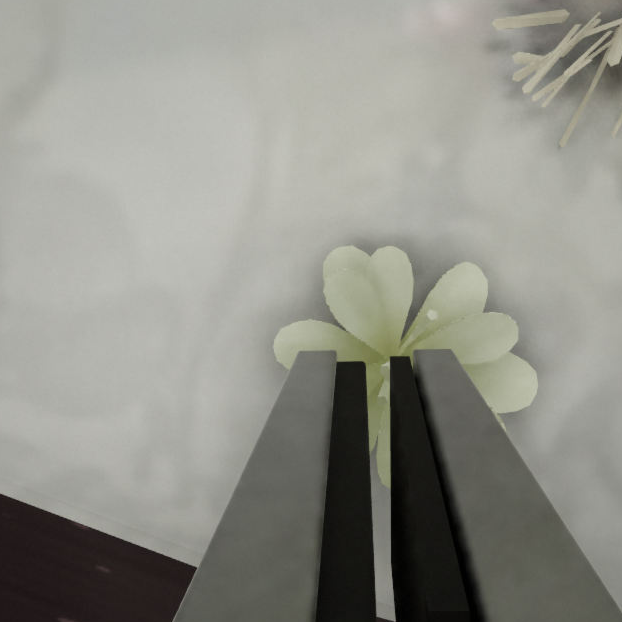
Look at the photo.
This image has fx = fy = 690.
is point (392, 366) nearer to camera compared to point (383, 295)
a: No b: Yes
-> b
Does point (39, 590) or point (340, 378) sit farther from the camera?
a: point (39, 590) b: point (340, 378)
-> a
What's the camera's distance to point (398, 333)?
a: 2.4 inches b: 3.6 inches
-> b
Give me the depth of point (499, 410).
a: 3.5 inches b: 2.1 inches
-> a
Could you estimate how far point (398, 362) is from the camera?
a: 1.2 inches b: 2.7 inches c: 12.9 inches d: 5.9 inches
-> b
